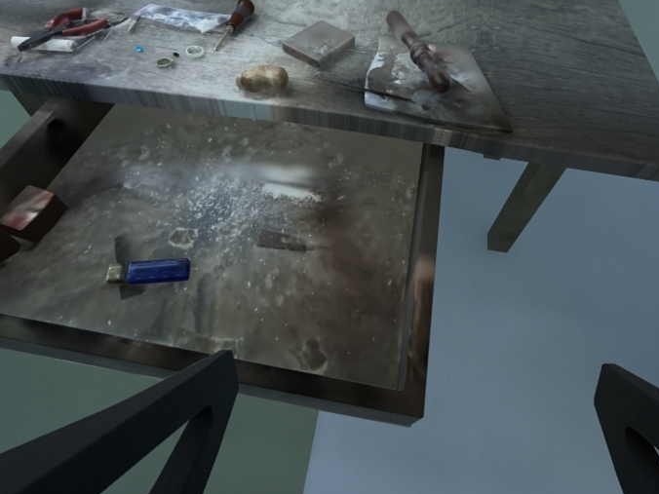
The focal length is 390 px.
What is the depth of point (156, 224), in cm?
45.8
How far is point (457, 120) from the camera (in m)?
0.451
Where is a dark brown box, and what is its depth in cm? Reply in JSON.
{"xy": [34, 210], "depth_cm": 42.1}
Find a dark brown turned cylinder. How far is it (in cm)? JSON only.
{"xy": [424, 56], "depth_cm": 48.3}
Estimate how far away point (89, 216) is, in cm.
45.4
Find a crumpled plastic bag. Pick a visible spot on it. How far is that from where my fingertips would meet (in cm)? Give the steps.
Where the fingertips would meet: at (408, 374), depth: about 10.8 cm
Crumpled plastic bag: at (204, 23), depth: about 51.9 cm
Forward = object depth - fingertip depth = 51.9 - 10.8 = 41.1 cm
Right of the fingertips: about -23.5 cm
Down from the fingertips: about -30.9 cm
Distance = sqrt(forward^2 + right^2 + down^2) = sqrt(41.1^2 + (-23.5)^2 + (-30.9)^2) = 56.5 cm
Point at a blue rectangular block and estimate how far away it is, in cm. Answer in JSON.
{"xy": [171, 271], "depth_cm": 41.7}
